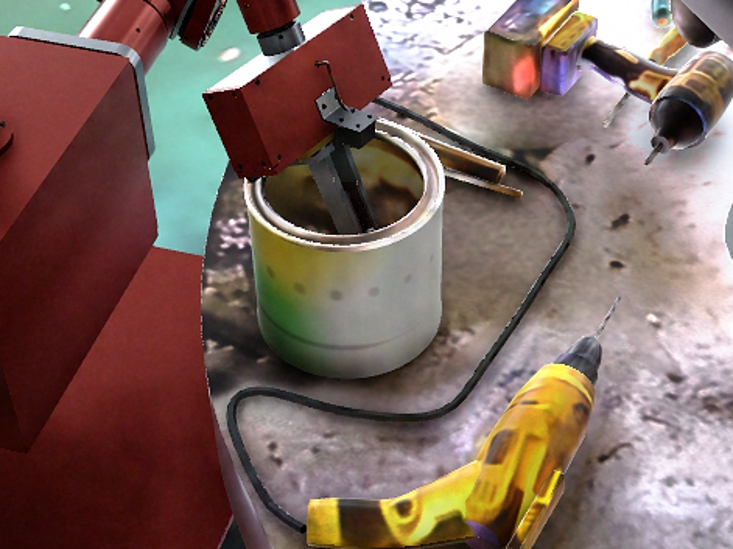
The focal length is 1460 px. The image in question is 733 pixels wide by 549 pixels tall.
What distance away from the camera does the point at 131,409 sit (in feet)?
5.10

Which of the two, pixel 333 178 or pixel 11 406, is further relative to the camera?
pixel 11 406

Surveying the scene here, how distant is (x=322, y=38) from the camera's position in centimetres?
114.9

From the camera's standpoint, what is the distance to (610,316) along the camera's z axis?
1.27 metres

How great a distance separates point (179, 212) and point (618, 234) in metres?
0.97

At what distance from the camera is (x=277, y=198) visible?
1262 millimetres

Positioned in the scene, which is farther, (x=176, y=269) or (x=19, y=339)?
(x=176, y=269)

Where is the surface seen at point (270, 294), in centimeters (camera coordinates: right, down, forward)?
(-7.9, 1.7, 120.3)

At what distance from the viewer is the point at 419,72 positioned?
1.53 metres

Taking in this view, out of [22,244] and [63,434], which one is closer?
[22,244]

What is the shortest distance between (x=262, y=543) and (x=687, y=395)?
37.0 cm

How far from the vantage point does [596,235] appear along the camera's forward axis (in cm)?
134.9

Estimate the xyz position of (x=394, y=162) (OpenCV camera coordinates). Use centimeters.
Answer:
(2.4, -9.6, 125.4)

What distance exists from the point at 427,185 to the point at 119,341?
0.58m

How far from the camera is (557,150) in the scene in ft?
4.72

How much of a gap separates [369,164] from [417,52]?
33.0 cm

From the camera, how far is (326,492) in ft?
3.76
